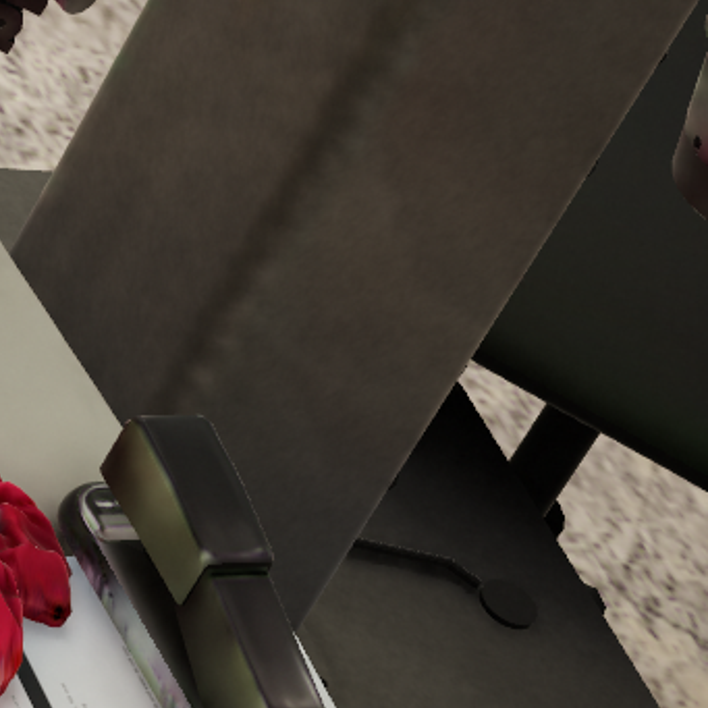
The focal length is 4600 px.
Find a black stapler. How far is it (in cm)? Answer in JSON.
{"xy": [185, 605], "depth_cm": 142.1}
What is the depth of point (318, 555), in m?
1.911
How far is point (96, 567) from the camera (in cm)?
145.0
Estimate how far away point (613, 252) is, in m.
2.167
